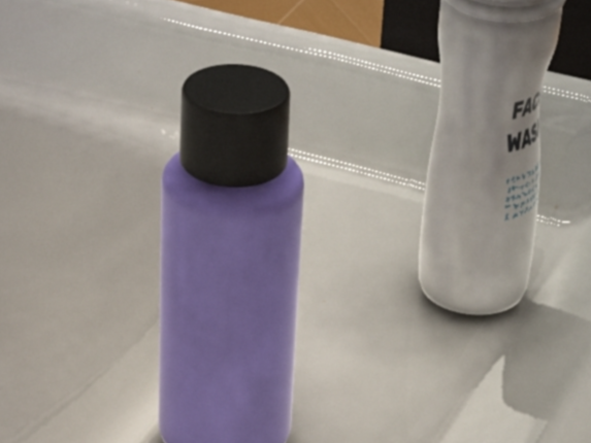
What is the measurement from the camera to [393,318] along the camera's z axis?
69.5 cm

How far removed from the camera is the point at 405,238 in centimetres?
73.9

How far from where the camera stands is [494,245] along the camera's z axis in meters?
0.681

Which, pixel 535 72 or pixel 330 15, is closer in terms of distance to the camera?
pixel 535 72

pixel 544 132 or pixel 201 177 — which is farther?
pixel 544 132

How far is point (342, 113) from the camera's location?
78.8 centimetres

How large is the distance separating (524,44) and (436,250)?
8.3 centimetres

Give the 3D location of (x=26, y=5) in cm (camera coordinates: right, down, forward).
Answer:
(-10.8, -8.7, 83.6)

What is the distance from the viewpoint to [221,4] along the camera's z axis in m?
2.569

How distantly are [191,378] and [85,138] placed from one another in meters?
0.223

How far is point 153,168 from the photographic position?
2.595 feet

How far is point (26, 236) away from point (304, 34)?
5.30 inches

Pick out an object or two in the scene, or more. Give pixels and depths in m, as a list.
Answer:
- purple shampoo bottle (247, 340): 0.595 m
- white facial cleanser (492, 96): 0.653 m

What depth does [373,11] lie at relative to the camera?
257.3 cm

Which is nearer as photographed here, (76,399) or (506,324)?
(506,324)

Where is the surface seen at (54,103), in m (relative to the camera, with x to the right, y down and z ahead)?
(-0.095, -0.046, 0.817)

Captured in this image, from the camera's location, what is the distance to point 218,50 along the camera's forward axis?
31.85 inches

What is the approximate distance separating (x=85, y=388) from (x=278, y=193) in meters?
0.222
